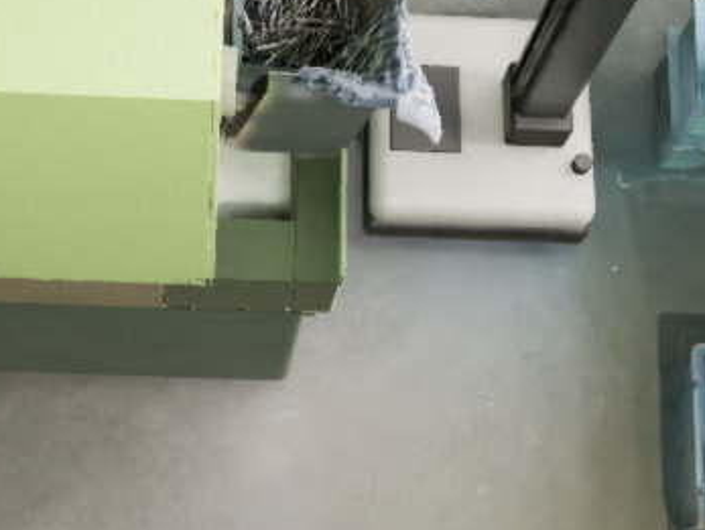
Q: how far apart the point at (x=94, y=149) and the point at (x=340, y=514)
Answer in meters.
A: 1.40
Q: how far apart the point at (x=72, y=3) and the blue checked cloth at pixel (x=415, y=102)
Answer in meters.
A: 0.57
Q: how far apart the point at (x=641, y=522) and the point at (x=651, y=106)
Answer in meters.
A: 0.95
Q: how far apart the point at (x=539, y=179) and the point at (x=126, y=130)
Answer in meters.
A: 1.48
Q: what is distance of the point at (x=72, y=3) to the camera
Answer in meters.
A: 1.52
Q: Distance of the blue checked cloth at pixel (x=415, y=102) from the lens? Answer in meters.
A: 1.92
